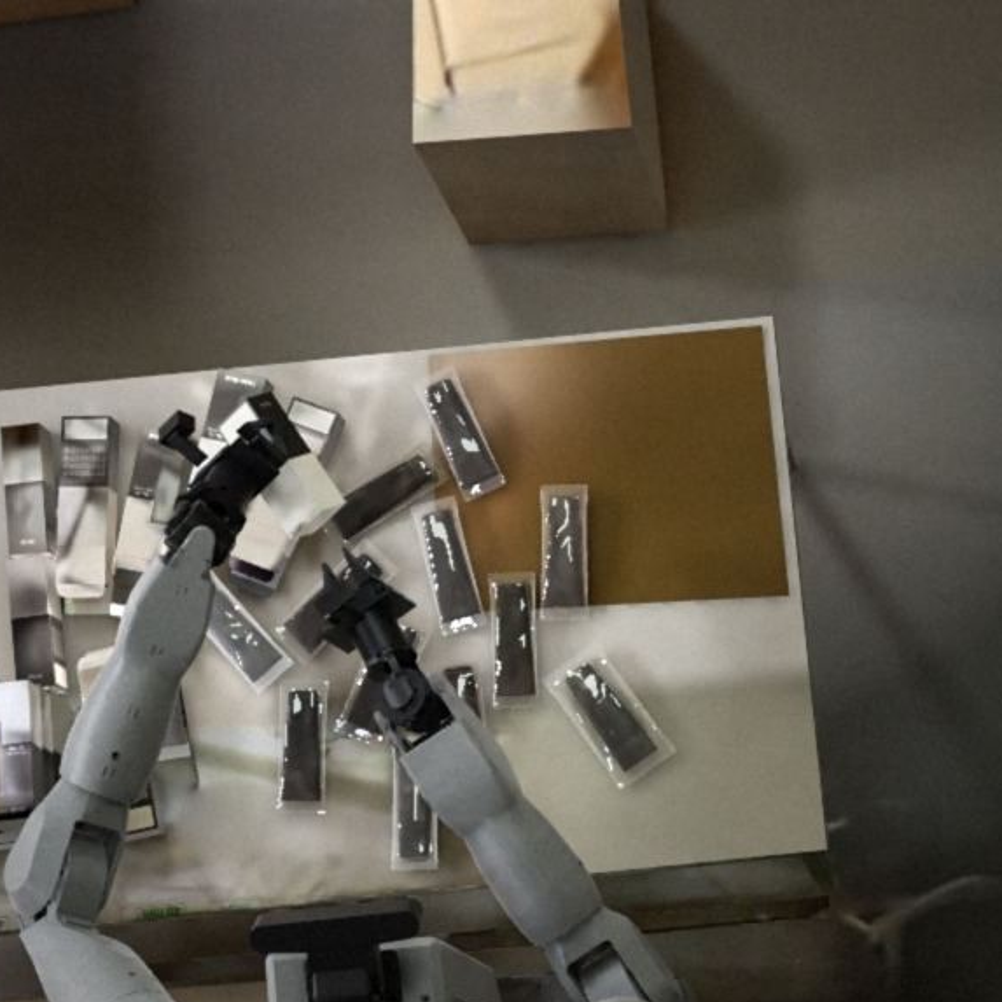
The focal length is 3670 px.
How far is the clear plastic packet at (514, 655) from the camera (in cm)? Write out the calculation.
Physical size: about 16.8 cm
Endpoints: (511, 572), (516, 708)
Size in pixels = sqrt((516 - 511)^2 + (708 - 572)^2) = 136 px
Distance = focal length * physical size / size in pixels = 3670 * 16.8 / 136 = 453.4 cm
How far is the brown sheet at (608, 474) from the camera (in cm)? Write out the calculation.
Physical size: about 42.8 cm
Endpoints: (433, 490), (776, 460)
Size in pixels = sqrt((776 - 433)^2 + (490 - 460)^2) = 344 px
Distance = focal length * physical size / size in pixels = 3670 * 42.8 / 344 = 456.6 cm
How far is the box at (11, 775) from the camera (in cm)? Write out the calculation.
Physical size: about 17.3 cm
Endpoints: (7, 682), (14, 828)
Size in pixels = sqrt((14 - 7)^2 + (828 - 682)^2) = 146 px
Distance = focal length * physical size / size in pixels = 3670 * 17.3 / 146 = 434.9 cm
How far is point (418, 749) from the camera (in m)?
4.234
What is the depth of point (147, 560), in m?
4.570
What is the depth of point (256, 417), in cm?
436.2
